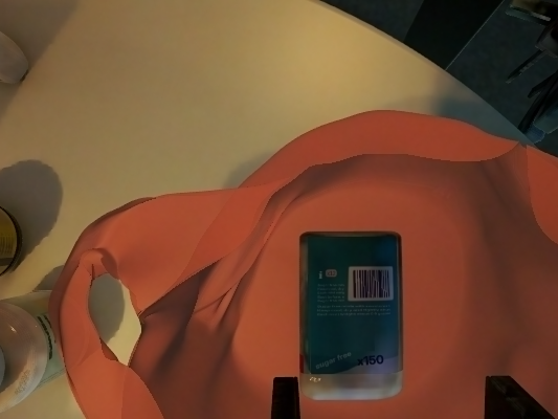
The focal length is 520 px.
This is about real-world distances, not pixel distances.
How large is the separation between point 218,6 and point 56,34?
4.19 inches

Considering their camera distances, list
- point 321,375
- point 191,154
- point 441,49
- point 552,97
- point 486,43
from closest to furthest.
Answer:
point 321,375 → point 191,154 → point 552,97 → point 441,49 → point 486,43

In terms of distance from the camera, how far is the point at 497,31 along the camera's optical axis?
139.6 centimetres

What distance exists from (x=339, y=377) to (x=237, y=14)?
23.3 cm

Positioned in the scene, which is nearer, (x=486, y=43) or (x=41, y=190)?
(x=41, y=190)

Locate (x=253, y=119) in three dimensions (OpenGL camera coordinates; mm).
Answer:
(-16, 57, -337)

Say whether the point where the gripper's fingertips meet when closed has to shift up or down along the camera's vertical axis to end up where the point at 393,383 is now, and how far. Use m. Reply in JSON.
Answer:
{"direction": "down", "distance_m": 0.037}

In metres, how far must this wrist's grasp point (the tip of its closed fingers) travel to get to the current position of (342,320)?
0.13

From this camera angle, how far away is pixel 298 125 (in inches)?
13.21

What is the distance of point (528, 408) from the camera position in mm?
133

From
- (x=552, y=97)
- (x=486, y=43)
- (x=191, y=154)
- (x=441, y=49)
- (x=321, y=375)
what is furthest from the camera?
(x=486, y=43)

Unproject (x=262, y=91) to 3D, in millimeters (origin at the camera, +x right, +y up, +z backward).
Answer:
(-11, 76, -337)

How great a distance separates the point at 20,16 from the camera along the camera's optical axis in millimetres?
345

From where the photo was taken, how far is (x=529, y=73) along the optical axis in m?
1.38

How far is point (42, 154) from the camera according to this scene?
0.34m

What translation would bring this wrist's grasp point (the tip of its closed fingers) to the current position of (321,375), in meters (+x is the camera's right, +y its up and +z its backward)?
(-0.010, -0.032, -0.127)

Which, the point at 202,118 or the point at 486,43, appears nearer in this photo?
the point at 202,118

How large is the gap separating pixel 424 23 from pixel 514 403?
0.66m

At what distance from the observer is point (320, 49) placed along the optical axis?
337 mm

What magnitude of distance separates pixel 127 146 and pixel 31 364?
142mm

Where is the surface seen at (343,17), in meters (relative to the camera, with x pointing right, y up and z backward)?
(0.042, 0.124, -0.338)

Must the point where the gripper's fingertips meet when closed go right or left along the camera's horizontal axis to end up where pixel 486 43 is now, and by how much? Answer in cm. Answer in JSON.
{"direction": "right", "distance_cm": 52.6}

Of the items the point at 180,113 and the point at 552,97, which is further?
the point at 552,97

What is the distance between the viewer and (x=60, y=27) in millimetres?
343

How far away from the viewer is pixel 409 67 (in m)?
0.34

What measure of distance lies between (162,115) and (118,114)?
28mm
